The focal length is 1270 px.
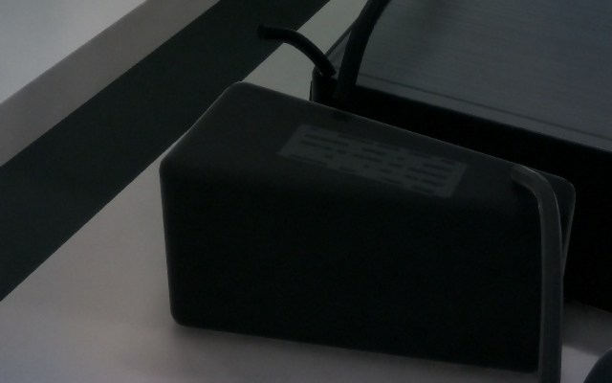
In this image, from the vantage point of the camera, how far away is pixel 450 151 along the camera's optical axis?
0.31 m

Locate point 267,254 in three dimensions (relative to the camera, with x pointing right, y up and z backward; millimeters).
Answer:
(-10, -15, -314)

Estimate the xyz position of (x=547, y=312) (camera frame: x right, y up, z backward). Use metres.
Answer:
(0.047, -0.023, -0.246)

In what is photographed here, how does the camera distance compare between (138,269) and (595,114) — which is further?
(138,269)

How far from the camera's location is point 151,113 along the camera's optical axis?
1745mm

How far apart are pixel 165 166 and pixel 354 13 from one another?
0.19 metres

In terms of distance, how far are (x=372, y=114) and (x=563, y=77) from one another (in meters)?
0.05

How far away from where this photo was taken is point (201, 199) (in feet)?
1.01

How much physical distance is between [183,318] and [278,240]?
0.04 metres

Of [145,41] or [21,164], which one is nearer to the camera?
[145,41]

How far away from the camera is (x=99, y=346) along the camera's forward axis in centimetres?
33.3

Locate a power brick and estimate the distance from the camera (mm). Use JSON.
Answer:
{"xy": [330, 185], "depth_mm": 300}

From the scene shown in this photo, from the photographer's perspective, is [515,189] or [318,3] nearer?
[515,189]

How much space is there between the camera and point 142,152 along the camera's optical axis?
1670mm

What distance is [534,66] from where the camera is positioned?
1.143 feet

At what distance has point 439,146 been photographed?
31.2 cm

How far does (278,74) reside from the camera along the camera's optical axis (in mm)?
443
